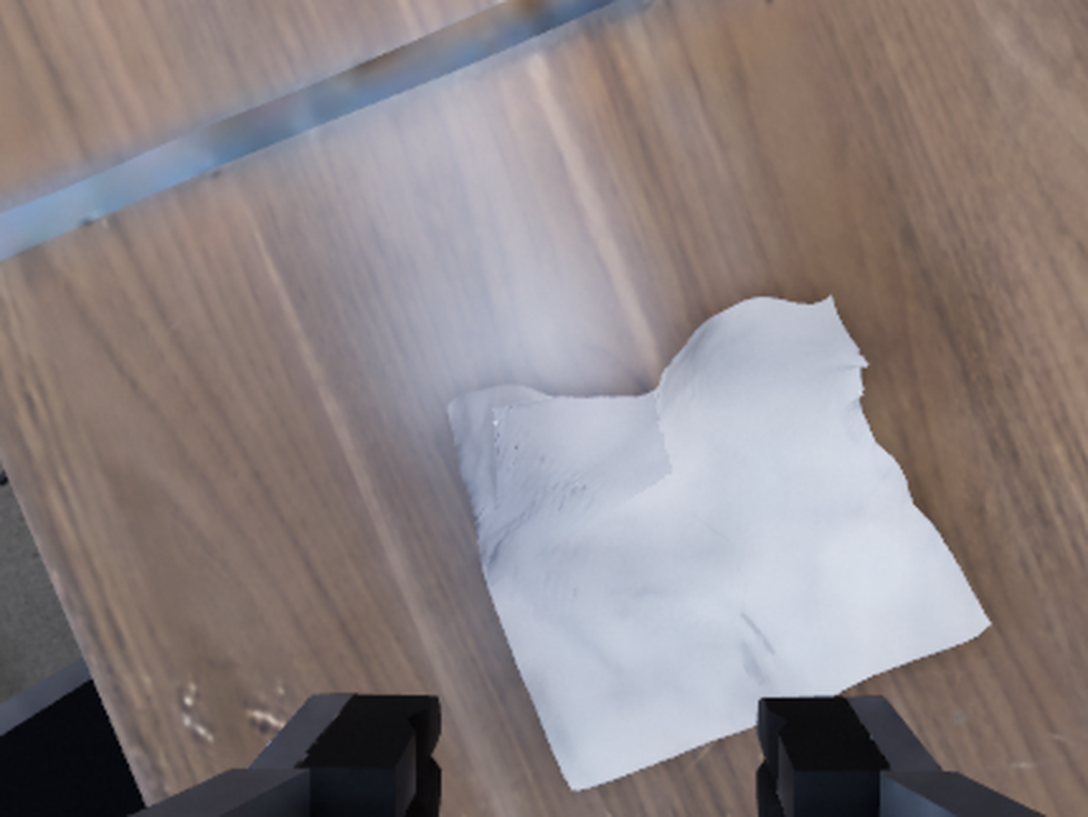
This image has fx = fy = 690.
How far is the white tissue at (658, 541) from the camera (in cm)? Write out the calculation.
Real span ≈ 14.0 cm
Endpoints: (494, 604), (888, 454)
Apparent span = √((888 - 494)² + (604 - 454)²) = 422 px
Distance = focal length × real span / apparent span = 690 × 14.0 / 422 = 22.9 cm
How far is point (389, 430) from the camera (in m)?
0.235
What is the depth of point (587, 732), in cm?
23.3
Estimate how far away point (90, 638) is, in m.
0.235
